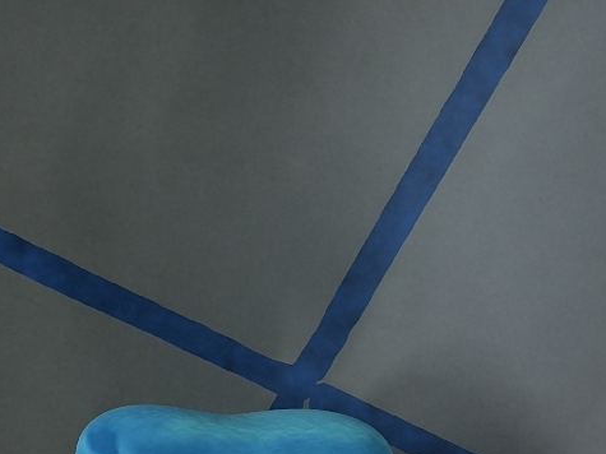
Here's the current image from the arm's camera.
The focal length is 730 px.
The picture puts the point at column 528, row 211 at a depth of 20.4 cm.
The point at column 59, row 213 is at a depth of 20.2 cm.
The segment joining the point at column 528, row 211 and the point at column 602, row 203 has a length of 2.0 cm.
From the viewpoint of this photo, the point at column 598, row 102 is 19.7 cm away.
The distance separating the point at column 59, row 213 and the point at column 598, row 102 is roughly 14.8 cm.
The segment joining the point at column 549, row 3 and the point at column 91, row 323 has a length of 15.1 cm.
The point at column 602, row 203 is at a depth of 20.4 cm.
